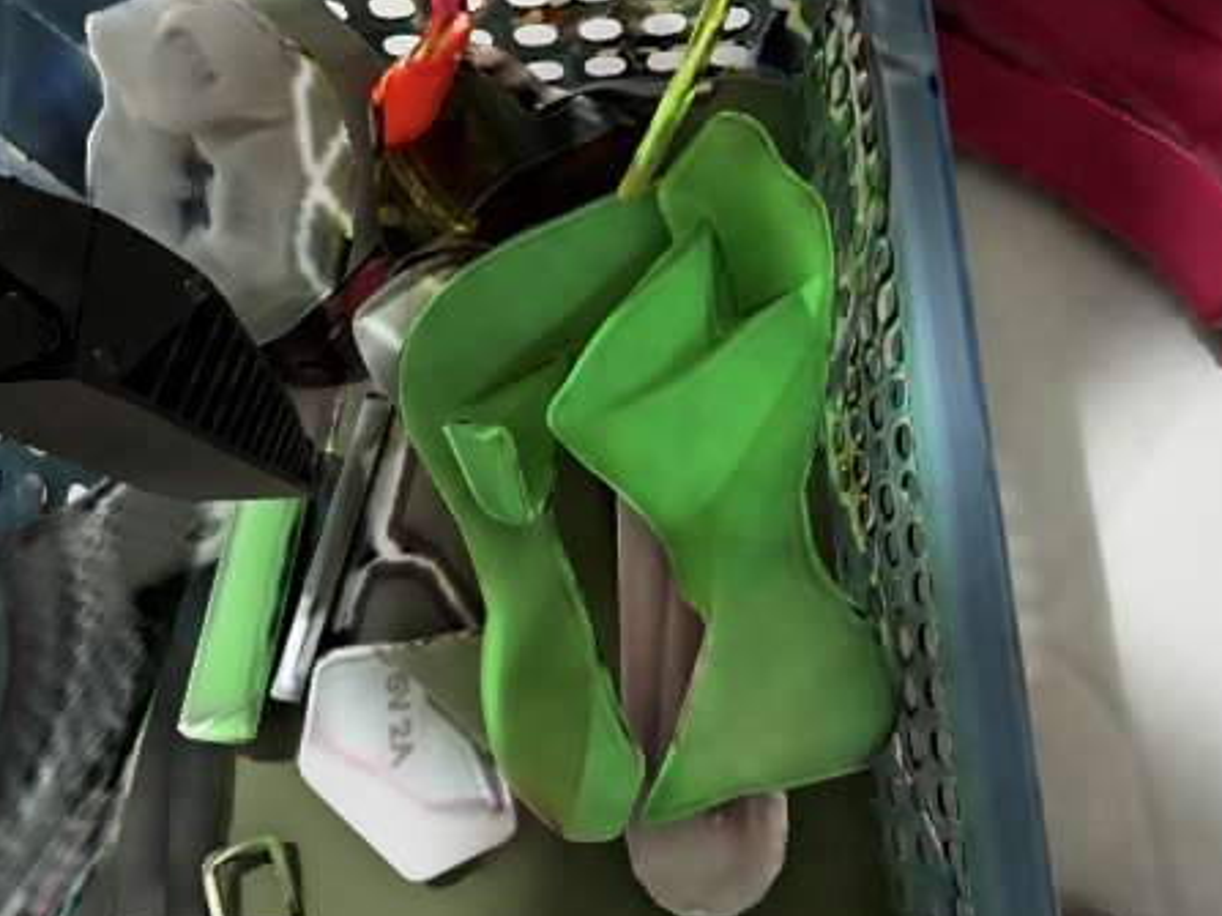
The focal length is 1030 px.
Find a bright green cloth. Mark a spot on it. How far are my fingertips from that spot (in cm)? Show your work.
Where the fingertips would meet: at (265, 700), depth ~ 18.1 cm
Bright green cloth: at (695, 318), depth ~ 20.6 cm
Forward = object depth - fingertip depth = 20.6 - 18.1 = 2.5 cm
Right of the fingertips ~ 7.6 cm
Down from the fingertips ~ -7.0 cm
Total distance = sqrt(forward**2 + right**2 + down**2) = sqrt(2.5**2 + 7.6**2 + (-7.0)**2) = 10.6 cm
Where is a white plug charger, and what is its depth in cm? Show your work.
Pixel: (405, 734)
Opposite edges: (380, 643), (427, 880)
Apparent size = sqrt((427 - 380)**2 + (880 - 643)**2) = 242 px
True size ~ 5.2 cm
Depth = focal length * true size / apparent size = 1030 * 5.2 / 242 = 22.1 cm
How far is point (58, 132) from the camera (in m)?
0.242
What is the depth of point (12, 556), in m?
0.215
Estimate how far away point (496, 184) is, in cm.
24.7
